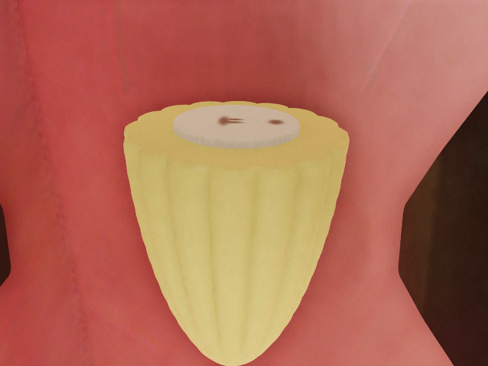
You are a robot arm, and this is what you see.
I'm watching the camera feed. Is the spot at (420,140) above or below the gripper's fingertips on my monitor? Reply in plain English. The spot at (420,140) appears above the gripper's fingertips in the shot.
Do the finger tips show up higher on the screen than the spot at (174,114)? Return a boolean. False.
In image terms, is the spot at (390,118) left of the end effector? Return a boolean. False
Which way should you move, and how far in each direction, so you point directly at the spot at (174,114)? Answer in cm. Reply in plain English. The alignment correction needed for the spot at (174,114) in the gripper's own frame is 0.5 cm left and 1.8 cm up.
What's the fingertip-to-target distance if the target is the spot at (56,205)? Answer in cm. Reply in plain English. Measured at the fingertips, my distance to the spot at (56,205) is 3.2 cm.
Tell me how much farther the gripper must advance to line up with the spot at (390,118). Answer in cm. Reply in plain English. Along the tool axis, the spot at (390,118) sits beyond the tool tip by 1.6 cm.
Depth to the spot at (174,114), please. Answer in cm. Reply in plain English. From the lens, the spot at (174,114) is about 9.2 cm away.
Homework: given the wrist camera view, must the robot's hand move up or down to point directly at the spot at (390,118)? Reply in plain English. Going by the hand-eye camera, the hand must shift toward the spot at (390,118) up.
